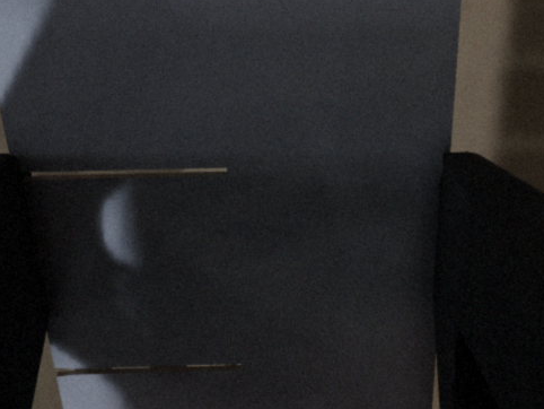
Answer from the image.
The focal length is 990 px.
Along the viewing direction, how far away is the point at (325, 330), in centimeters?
Close to 8.5cm.
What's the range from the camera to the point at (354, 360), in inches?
3.4in, roughly.
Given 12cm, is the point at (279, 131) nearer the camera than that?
yes
